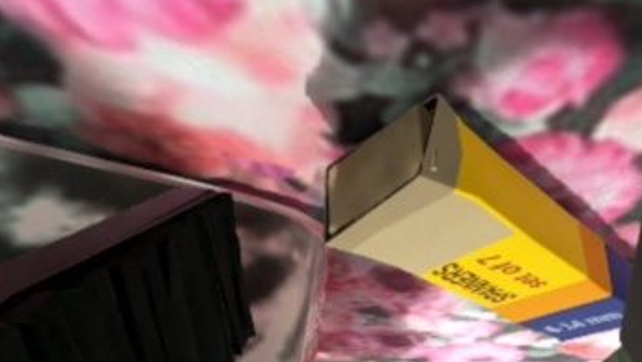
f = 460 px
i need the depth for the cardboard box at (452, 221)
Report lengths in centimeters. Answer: Maybe 10.0 centimetres.
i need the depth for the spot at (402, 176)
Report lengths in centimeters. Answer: Maybe 9.4 centimetres.
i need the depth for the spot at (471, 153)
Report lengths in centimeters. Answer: Maybe 9.8 centimetres.
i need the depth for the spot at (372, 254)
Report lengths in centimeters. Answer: Maybe 11.4 centimetres.
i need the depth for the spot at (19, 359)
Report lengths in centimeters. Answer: Maybe 4.5 centimetres.
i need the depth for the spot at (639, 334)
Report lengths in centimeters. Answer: Maybe 6.2 centimetres.
